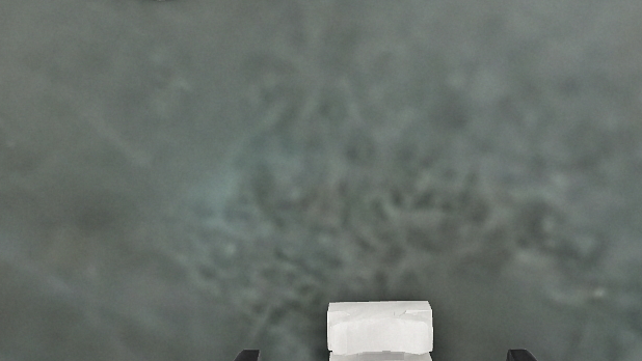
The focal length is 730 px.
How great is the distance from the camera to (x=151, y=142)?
143mm

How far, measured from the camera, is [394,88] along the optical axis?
0.14 m

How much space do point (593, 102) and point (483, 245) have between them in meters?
0.04

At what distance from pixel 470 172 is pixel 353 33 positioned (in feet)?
0.11

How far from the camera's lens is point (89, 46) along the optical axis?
0.467 ft

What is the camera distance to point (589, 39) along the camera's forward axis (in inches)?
5.45

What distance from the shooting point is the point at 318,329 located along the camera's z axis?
0.471 feet

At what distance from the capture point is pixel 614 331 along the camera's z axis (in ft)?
0.46

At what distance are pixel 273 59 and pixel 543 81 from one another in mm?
52

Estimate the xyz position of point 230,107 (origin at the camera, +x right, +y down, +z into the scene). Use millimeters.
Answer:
(-17, -14, 142)

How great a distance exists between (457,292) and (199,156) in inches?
2.23

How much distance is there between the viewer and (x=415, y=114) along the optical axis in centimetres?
14.1

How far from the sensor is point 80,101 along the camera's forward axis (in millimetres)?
143

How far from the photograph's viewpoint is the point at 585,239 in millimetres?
141

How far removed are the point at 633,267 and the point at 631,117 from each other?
1.14 inches

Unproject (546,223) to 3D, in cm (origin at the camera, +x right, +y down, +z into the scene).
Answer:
(4.4, 0.8, 14.1)

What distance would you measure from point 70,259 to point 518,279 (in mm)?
87

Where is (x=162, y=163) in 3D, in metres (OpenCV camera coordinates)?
(-0.031, -0.003, 0.143)
